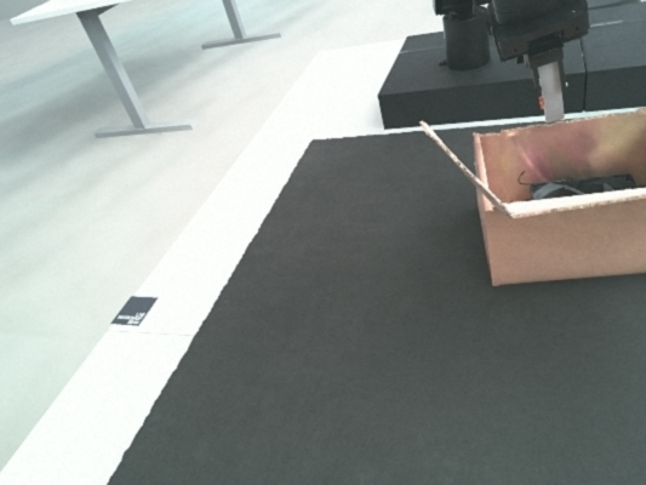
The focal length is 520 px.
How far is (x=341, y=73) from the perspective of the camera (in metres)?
0.989

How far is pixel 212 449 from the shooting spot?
1.323 ft

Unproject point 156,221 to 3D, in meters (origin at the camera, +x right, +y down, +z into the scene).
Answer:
(-0.700, -0.089, 2.213)

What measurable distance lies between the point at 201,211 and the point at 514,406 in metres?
0.486

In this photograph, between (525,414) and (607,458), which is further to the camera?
(525,414)

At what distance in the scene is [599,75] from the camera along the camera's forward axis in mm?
638

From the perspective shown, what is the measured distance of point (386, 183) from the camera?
0.632 meters

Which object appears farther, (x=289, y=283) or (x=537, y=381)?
(x=289, y=283)

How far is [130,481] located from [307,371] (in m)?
0.157

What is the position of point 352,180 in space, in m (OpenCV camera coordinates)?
(0.037, -0.079, 0.658)

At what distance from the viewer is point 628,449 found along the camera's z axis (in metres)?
0.327

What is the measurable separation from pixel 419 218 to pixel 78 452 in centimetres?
39.1

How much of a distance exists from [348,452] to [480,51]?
0.570 meters

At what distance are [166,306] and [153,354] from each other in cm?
6.8

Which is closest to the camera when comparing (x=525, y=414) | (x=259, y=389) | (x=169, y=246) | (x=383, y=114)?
(x=525, y=414)

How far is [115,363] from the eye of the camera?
20.61 inches

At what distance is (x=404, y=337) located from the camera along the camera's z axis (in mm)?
441

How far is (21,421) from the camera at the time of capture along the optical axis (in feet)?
4.956

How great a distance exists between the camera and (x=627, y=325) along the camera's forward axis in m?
0.396

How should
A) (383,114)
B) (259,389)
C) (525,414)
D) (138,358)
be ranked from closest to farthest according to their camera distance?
(525,414) < (259,389) < (138,358) < (383,114)

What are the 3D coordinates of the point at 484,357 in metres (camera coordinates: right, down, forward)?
(0.126, 0.090, 0.406)

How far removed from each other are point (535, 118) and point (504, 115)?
0.039 meters

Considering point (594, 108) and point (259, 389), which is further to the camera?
point (594, 108)
